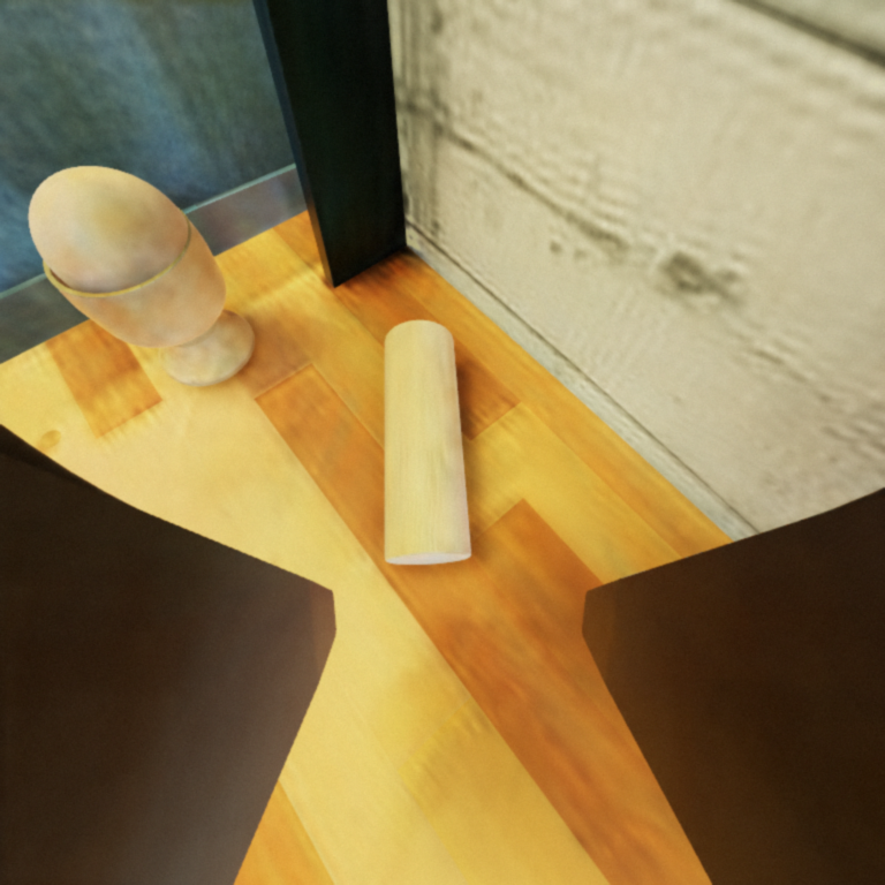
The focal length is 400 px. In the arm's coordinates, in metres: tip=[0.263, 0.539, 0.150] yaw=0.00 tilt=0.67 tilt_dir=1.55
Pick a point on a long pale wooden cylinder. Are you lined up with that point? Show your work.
Long pale wooden cylinder: pixel (414, 376)
Spot straight below the gripper: (451, 610)
Gap right in the picture: about -0.014 m
Gap up in the picture: about 0.079 m
Picture right, in the arm's axes = (cos(yaw), sin(yaw)) = (cos(0.00), sin(0.00)) = (1.000, 0.000)
Picture up, in the arm's axes = (-sin(yaw), cos(yaw)) = (0.000, 1.000)
Move = gap right * picture right + gap up * picture up = -0.014 * (1.000, 0.000) + 0.079 * (0.000, 1.000) = (-0.014, 0.079) m
Target = tip + move = (0.263, 0.539) + (-0.014, 0.079) = (0.249, 0.618) m
Length of the move = sqrt((-0.014)^2 + 0.079^2) = 0.080 m
Lined up (within 0.02 m)? 0.080 >= 0.02, so no
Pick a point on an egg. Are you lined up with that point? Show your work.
Egg: pixel (137, 240)
Spot straight below the gripper: (451, 610)
Gap right in the picture: about -0.095 m
Gap up in the picture: about 0.102 m
Picture right, in the arm's axes = (cos(yaw), sin(yaw)) = (cos(0.00), sin(0.00)) = (1.000, 0.000)
Picture up, in the arm's axes = (-sin(yaw), cos(yaw)) = (0.000, 1.000)
Move = gap right * picture right + gap up * picture up = -0.095 * (1.000, 0.000) + 0.102 * (0.000, 1.000) = (-0.095, 0.102) m
Target = tip + move = (0.263, 0.539) + (-0.095, 0.102) = (0.168, 0.641) m
Length of the move = sqrt((-0.095)^2 + 0.102^2) = 0.139 m
Lined up (within 0.02 m)? 0.139 >= 0.02, so no
